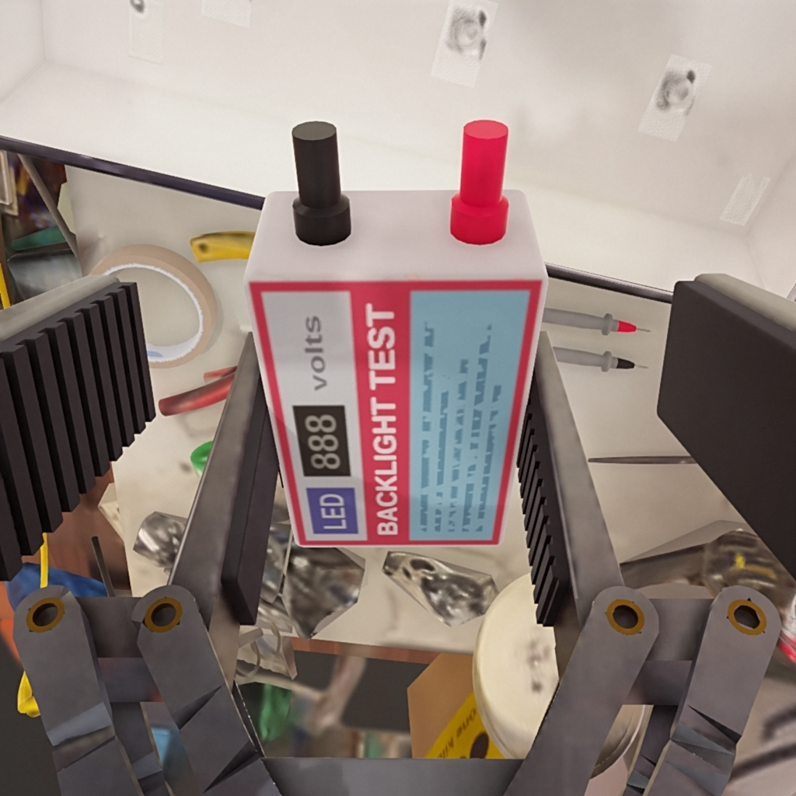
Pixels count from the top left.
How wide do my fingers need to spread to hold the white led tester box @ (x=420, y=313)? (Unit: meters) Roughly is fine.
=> 0.06
